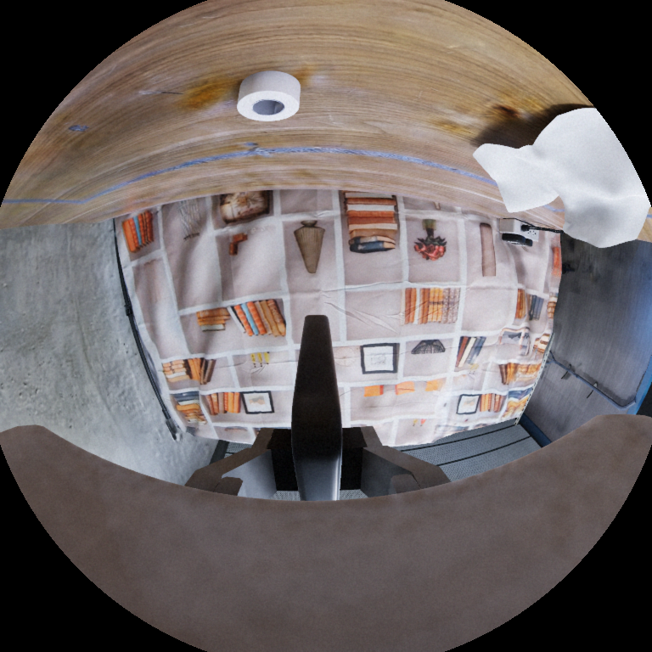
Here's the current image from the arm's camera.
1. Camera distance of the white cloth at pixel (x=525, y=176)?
0.175 m
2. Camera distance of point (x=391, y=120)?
0.187 m
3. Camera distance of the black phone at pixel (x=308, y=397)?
0.055 m
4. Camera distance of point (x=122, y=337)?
0.683 m
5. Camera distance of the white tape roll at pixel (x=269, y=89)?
0.113 m
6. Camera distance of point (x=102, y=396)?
0.543 m
